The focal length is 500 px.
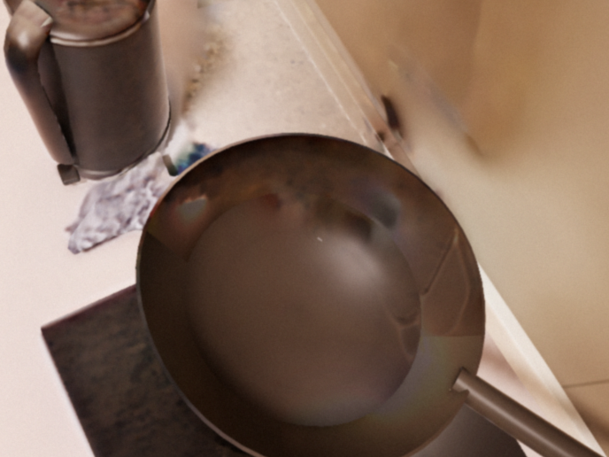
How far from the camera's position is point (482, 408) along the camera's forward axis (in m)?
0.44

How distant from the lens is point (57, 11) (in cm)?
42.0

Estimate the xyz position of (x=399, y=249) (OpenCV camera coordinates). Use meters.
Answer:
(0.103, 0.022, 0.542)

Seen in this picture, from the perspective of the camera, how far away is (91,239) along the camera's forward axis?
22.49 inches

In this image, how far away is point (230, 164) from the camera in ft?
1.58

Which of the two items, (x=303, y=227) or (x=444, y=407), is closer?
(x=444, y=407)

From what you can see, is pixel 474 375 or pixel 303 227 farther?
pixel 303 227

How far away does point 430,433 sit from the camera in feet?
1.39

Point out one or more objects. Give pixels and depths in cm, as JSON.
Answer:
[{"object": "black kettle", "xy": [68, 38], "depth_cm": 41.9}, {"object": "grey cloth", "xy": [134, 188], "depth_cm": 59.8}, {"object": "black wok", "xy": [242, 242], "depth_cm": 53.6}]

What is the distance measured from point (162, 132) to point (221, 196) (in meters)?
0.18

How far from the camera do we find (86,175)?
602mm

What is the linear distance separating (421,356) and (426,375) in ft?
0.08

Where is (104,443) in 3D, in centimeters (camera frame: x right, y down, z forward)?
(-20.1, 21.5, 50.8)

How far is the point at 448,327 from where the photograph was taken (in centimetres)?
49.2

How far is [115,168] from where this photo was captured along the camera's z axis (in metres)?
0.60

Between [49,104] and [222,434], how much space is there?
0.33 metres

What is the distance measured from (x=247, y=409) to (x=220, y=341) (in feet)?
0.24

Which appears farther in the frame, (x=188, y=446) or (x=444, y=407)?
(x=188, y=446)
